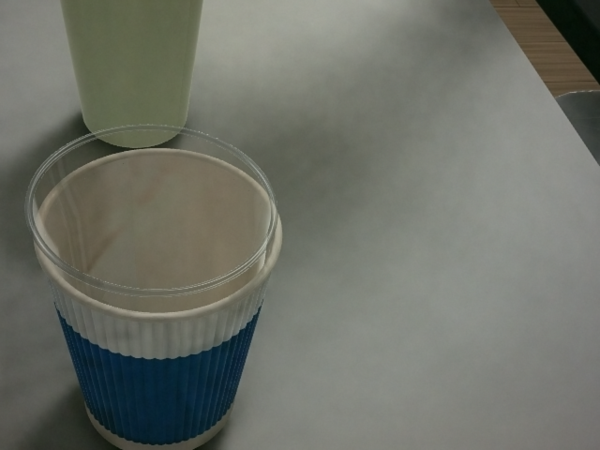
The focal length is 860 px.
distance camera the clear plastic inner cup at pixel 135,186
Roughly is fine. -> ~30cm
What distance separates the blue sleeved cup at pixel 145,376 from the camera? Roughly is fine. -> ~27cm
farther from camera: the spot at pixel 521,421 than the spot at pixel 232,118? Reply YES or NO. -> NO
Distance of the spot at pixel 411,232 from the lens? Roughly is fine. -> ~41cm
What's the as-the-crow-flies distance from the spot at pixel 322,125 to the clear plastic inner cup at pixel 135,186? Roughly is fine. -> ~19cm
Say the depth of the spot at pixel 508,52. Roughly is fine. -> ~54cm
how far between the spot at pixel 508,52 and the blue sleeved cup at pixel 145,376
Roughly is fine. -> ~36cm
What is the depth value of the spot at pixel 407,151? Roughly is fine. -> ~46cm
